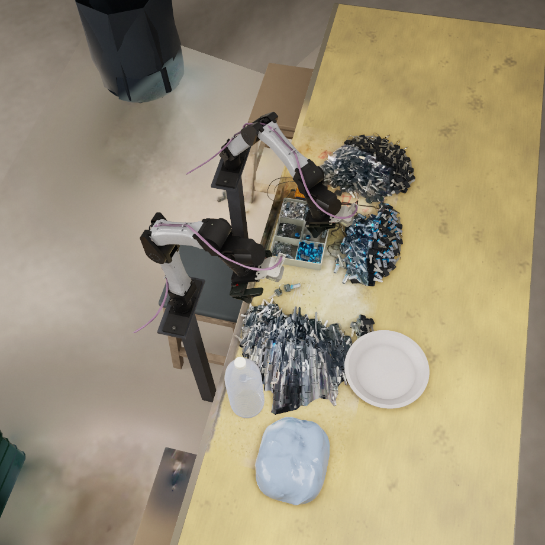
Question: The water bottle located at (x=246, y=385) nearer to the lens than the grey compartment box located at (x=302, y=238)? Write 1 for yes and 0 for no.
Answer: 1

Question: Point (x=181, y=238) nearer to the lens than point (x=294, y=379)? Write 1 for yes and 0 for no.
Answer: 1

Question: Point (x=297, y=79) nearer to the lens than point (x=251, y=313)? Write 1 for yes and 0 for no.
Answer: 0

